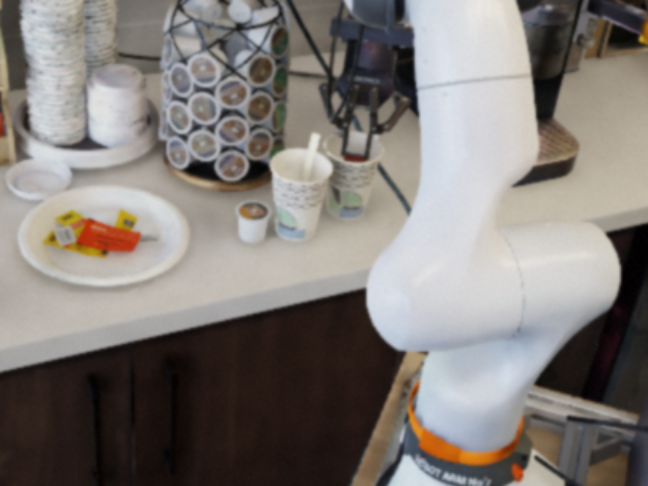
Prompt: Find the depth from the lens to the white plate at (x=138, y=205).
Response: 1.55 m, roughly.

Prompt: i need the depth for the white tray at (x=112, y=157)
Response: The camera is 1.61 m from the white tray at (x=112, y=157).

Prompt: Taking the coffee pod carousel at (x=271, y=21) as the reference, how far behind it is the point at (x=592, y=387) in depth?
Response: By about 0.50 m.

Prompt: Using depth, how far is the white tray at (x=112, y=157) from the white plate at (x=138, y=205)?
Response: The distance is about 0.11 m.

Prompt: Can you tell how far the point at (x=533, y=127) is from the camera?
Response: I'd estimate 0.96 m.

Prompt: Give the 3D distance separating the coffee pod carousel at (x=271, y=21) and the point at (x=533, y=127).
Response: Around 0.62 m, point to point.

